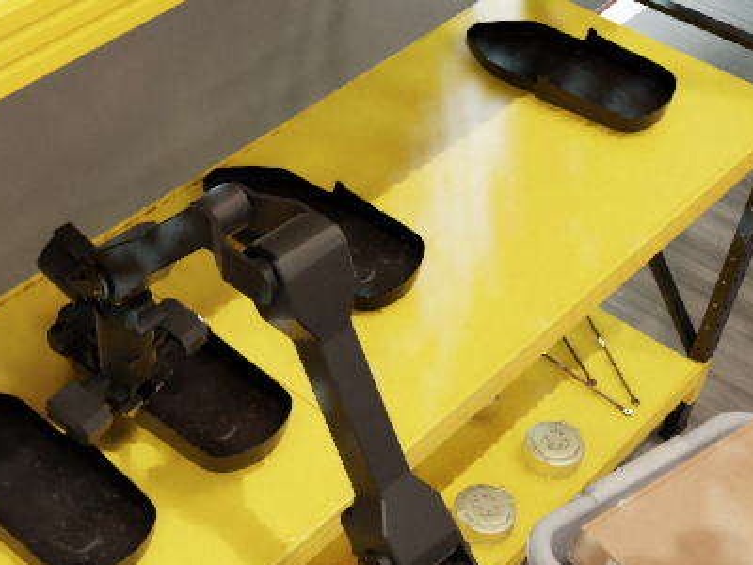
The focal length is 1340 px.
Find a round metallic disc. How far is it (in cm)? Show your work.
Location: (486, 505)
Edge pixels: (484, 484), (484, 545)
Apparent size = 545 - 484 = 61 px
Physical size ≈ 9.5 cm
Distance from the camera = focal length · physical size / apparent size = 1340 · 9.5 / 61 = 208.7 cm
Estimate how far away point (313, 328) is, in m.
1.028
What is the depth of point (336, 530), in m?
1.434
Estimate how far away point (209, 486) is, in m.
1.430
